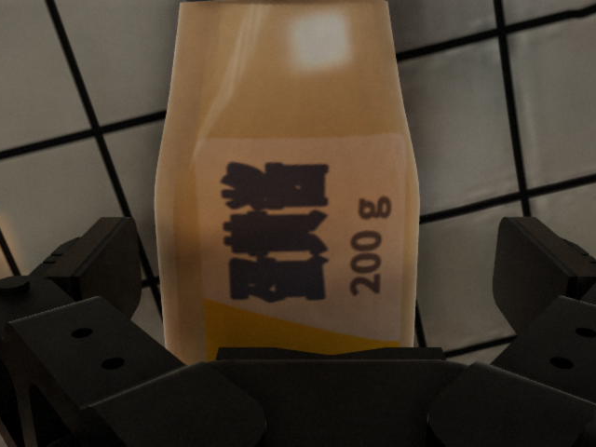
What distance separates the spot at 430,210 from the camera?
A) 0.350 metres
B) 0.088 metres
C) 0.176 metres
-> C)
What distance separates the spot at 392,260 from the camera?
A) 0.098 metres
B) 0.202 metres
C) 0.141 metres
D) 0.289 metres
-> C)
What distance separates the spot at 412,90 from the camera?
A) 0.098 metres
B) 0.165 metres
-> B)
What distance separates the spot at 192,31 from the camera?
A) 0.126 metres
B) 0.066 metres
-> A)
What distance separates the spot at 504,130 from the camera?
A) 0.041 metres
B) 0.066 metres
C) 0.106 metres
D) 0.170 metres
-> D)
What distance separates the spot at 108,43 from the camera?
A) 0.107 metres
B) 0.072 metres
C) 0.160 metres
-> C)
